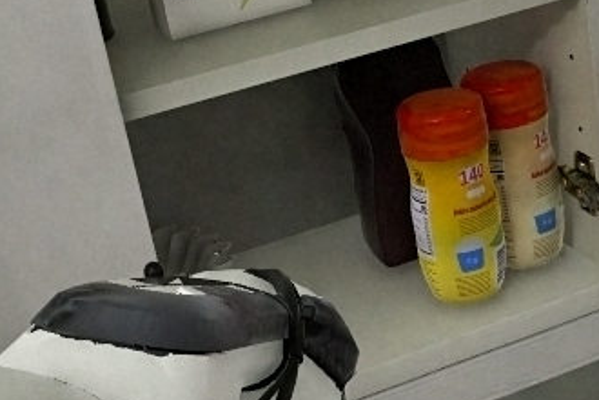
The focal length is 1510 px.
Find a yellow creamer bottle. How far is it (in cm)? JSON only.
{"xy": [456, 226], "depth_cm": 124.8}
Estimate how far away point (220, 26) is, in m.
1.176
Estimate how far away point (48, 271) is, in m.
1.042
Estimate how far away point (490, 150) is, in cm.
128.7
